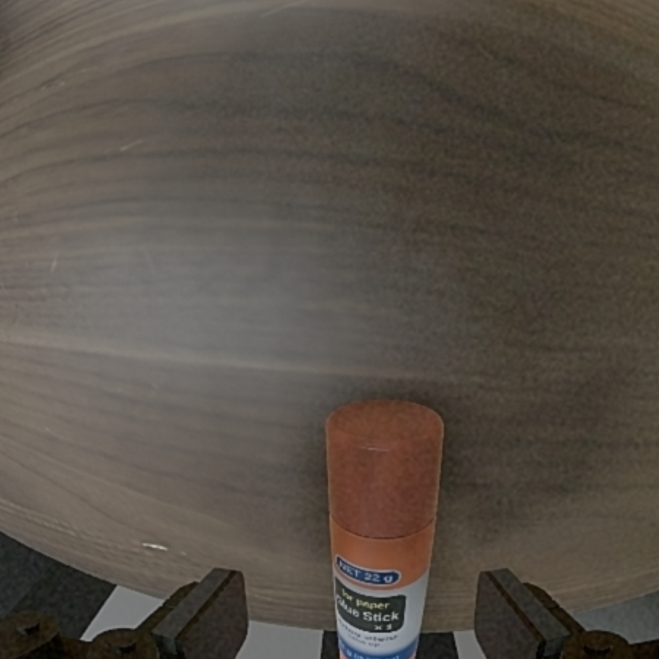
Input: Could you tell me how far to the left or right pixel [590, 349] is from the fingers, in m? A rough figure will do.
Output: 0.07 metres right
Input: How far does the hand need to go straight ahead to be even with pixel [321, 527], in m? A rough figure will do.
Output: 0.03 metres
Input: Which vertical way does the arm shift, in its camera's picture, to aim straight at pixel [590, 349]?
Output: up
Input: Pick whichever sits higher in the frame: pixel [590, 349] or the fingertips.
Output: pixel [590, 349]
